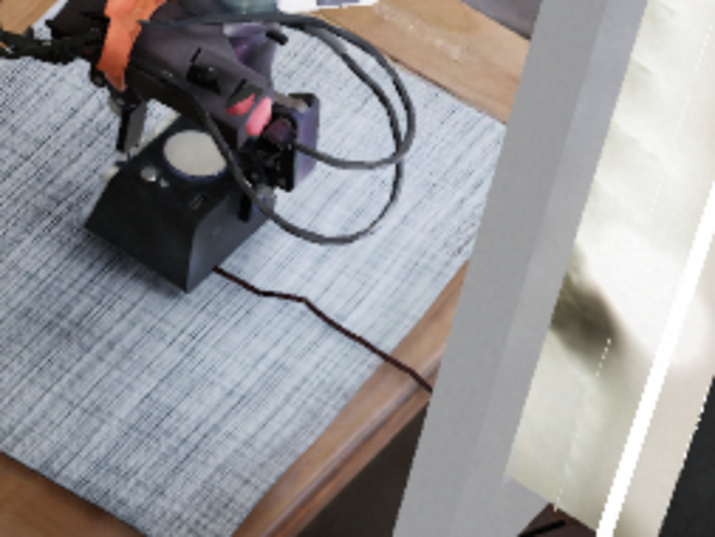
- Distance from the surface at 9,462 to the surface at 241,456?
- 14 cm
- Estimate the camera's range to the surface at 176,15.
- 235 cm
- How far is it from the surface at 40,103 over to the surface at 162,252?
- 17 cm
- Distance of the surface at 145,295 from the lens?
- 250 cm
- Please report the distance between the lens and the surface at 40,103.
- 260 cm
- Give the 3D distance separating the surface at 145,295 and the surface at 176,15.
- 22 cm
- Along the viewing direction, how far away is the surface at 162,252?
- 248 cm
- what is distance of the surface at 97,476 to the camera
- 239 cm
